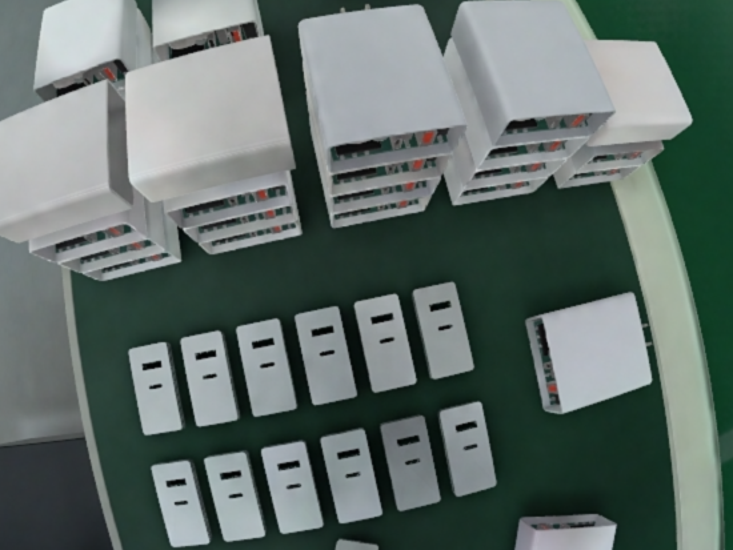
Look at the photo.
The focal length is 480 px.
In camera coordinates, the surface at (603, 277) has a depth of 271mm.
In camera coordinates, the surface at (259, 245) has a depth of 263mm.
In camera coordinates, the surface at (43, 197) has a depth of 157mm.
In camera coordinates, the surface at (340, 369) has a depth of 246mm.
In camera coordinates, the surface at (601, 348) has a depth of 236mm.
